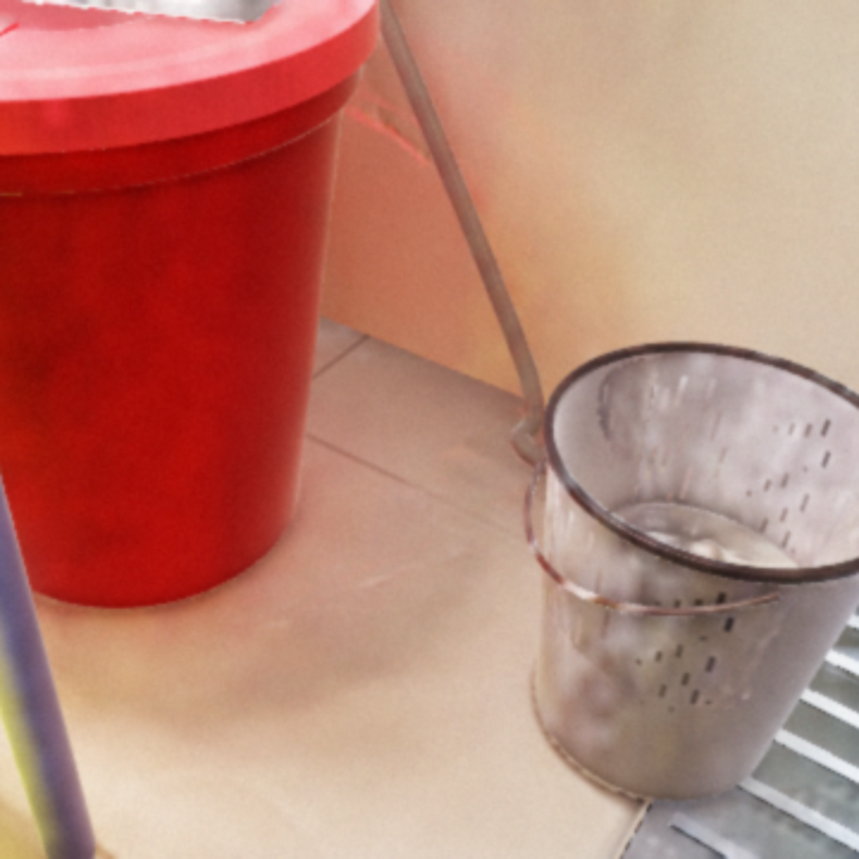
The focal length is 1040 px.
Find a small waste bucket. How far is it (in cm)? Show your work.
Position in the image: (800, 468)
Opposite edges: (550, 732), (801, 365)
Apparent size = √((801 − 550)² + (732 − 365)²) = 445 px
True size ≈ 36.8 cm
Distance = focal length × true size ÷ apparent size = 1040 × 36.8 ÷ 445 = 86.0 cm
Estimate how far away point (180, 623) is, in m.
1.010
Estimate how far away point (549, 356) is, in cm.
124.2
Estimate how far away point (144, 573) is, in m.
0.988
